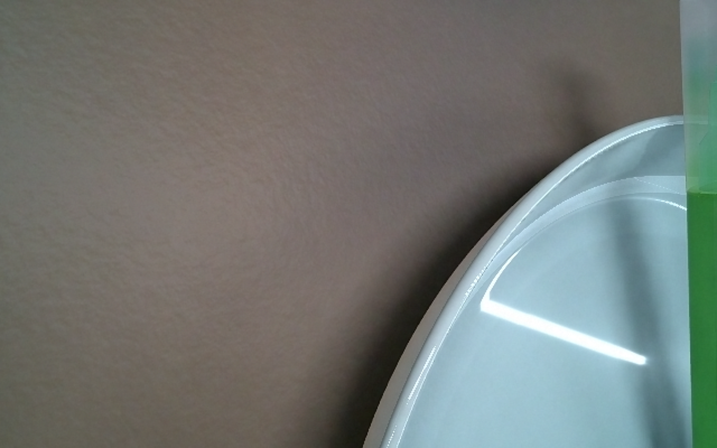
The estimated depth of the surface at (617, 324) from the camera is 124 mm.
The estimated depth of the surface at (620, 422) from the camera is 122 mm.
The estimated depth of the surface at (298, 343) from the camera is 91 mm.
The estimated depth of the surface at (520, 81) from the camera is 120 mm.
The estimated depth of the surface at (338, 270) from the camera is 96 mm.
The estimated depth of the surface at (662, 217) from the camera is 134 mm.
